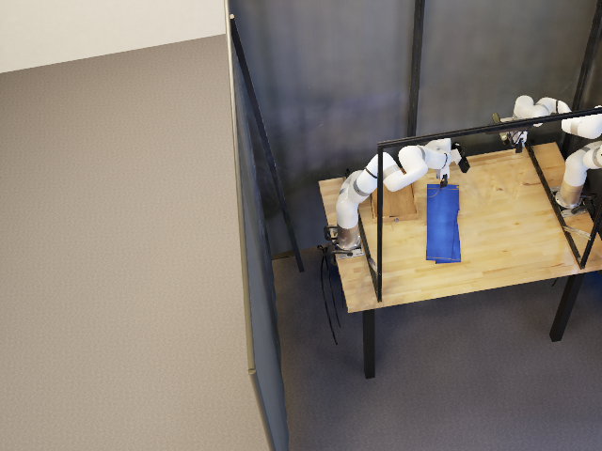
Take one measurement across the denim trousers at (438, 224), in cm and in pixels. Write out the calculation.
Real size ≈ 14.8 cm
Edge pixels: (427, 224), (458, 224)
Size in pixels = 458 - 427 = 31 px
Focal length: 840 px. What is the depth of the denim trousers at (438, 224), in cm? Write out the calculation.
Distance from the camera = focal length · real size / size in pixels = 840 · 14.8 / 31 = 401.0 cm
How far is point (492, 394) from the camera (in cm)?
436.5
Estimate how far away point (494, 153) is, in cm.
428.6
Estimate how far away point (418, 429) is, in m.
4.278
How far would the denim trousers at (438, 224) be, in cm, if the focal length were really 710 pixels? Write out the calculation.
Distance from the camera = focal length · real size / size in pixels = 710 · 14.8 / 31 = 339.0 cm
